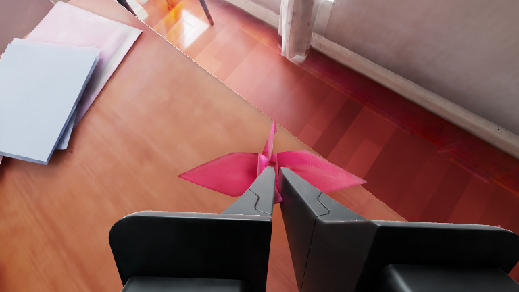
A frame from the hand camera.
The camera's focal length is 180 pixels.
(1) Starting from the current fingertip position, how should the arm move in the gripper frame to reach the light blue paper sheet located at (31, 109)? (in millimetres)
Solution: 300 mm to the left, 15 mm up, 140 mm forward
